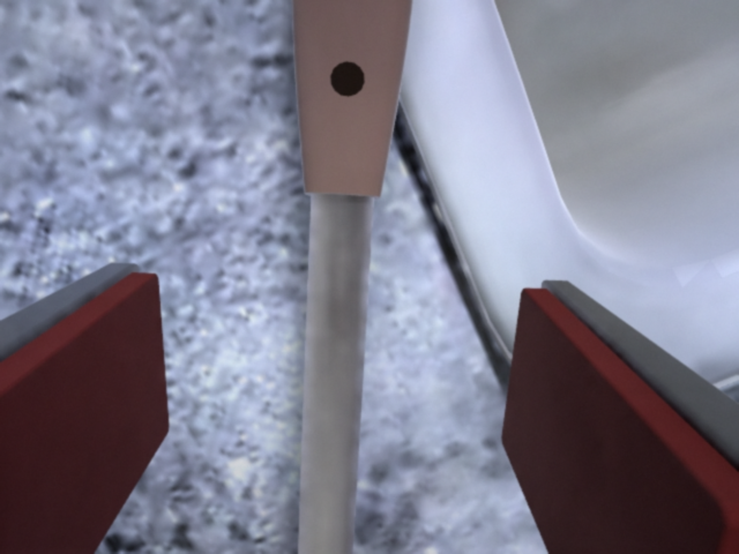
Q: Where's the brown handled steel ladle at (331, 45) relative to you, gripper frame, all three ways? A rough figure will do.
A: 0 in left, 2 in up and 2 in forward
Q: How far to the left or right of where the gripper is pointing is pixel (196, 478)? A rough figure will do.
A: 2 in left
Q: how far forward must the claw go to be level with pixel (209, 296)
A rough figure will do.
A: 3 in
Q: Relative to my fingertips, how far to the side is pixel (437, 197)? A rough figure will do.
A: 1 in right
Q: If we only count the gripper's forward direction, how far is pixel (437, 197) from the fingertips? A rough figure will do.
A: 3 in
Q: Pixel (209, 296) is on the left or the right of the end effector?
A: left
